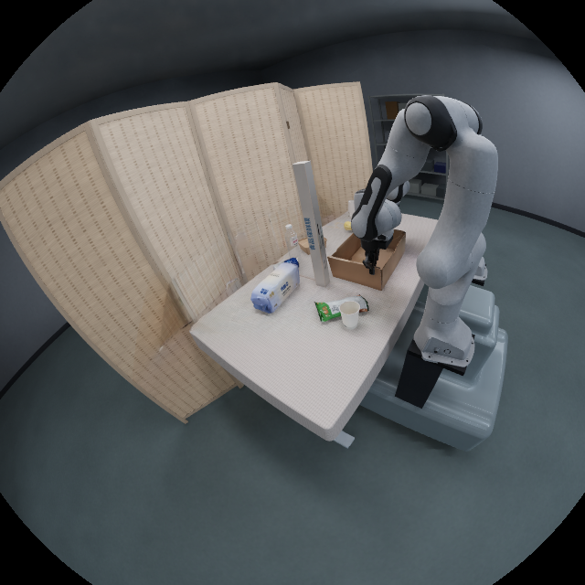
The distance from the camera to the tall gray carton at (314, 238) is 930 millimeters.
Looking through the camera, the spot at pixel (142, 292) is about 923 millimeters away.
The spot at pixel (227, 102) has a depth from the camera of 1003 millimeters.
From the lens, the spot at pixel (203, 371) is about 1309 millimeters away.
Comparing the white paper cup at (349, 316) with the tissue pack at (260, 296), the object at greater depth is the tissue pack.
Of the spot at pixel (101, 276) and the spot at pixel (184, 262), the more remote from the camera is the spot at pixel (184, 262).
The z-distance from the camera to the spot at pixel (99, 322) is 833 millimeters.
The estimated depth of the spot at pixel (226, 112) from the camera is 1033 millimeters.
